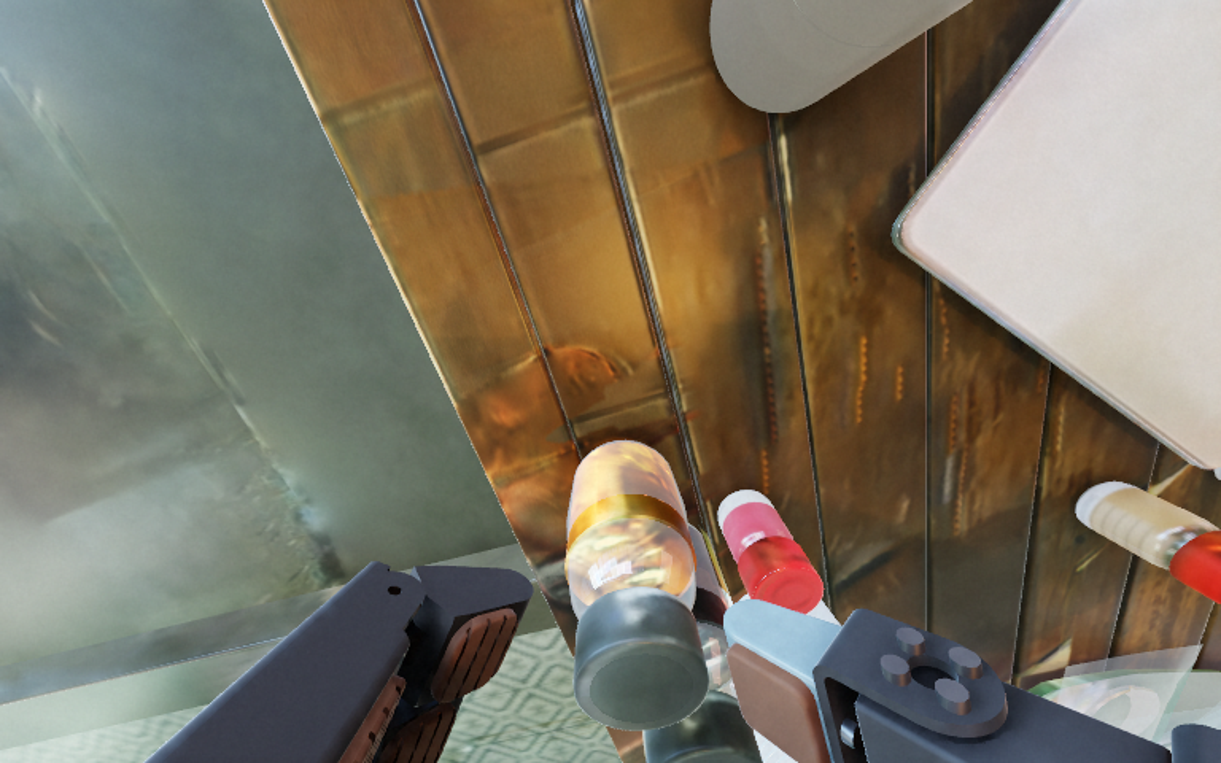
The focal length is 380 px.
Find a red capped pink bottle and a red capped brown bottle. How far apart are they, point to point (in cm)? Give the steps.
Red capped pink bottle: pixel (740, 517), depth ≈ 16.0 cm
Red capped brown bottle: pixel (1159, 528), depth ≈ 15.5 cm
Gap across the image ≈ 16.9 cm
Depth gap = 16.0 − 15.5 = 0.5 cm
Distance = √(gap across the image² + depth gap²) = √(16.9² + 0.5²) = 16.9 cm
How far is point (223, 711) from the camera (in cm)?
4.4
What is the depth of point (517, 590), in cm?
8.8
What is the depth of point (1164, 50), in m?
0.108
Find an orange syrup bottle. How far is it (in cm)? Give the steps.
Location: (628, 484)
Edges: (567, 532), (688, 522)
Size in pixels = √((688 − 567)² + (532 − 522)²) = 121 px
Actual size ≈ 4.1 cm
Distance from the camera = focal length × actual size / size in pixels = 380 × 4.1 / 121 = 12.9 cm
